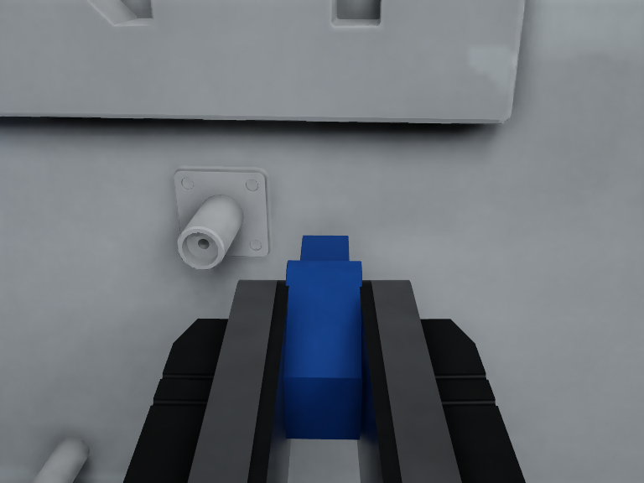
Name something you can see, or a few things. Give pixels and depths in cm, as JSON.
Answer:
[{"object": "small blue block", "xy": [311, 354], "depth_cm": 7.2}]

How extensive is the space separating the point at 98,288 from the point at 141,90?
0.05 metres

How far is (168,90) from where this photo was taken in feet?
0.34

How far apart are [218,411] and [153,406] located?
10 millimetres

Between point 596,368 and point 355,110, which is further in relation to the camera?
point 596,368

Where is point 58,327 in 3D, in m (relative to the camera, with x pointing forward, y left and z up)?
(0.137, 0.058, -0.019)

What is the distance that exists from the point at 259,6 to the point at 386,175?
0.04 meters

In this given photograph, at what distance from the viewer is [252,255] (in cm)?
12.2

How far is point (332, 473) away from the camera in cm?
14.7

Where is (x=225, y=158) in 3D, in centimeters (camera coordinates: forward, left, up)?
(11.6, 1.8, 1.6)

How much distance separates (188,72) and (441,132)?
0.04 metres

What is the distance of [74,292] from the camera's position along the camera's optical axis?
0.13m

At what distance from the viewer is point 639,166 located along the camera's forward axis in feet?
0.36

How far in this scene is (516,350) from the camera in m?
0.13

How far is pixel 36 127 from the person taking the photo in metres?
0.12

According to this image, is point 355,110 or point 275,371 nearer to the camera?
point 275,371

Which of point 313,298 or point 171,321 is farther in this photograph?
point 171,321

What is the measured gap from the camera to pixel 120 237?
0.412 feet
